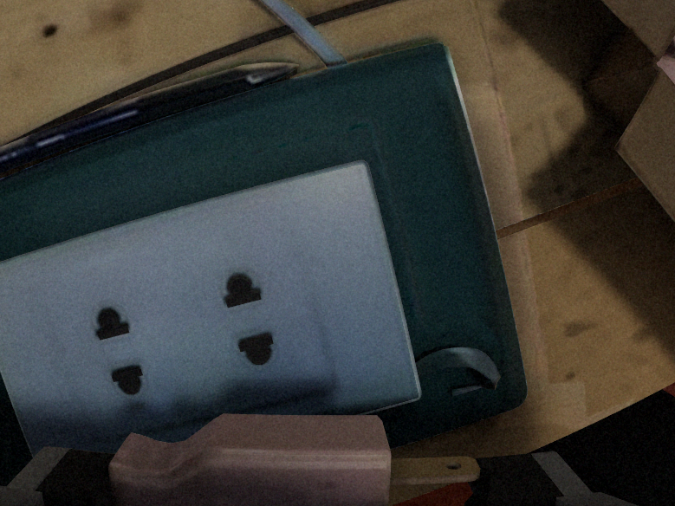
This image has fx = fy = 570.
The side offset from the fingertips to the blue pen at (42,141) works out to 9.2cm to the left.
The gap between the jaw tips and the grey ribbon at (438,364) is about 9.7cm.
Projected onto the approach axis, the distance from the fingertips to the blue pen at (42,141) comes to 10.1cm.
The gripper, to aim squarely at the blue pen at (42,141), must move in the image up.
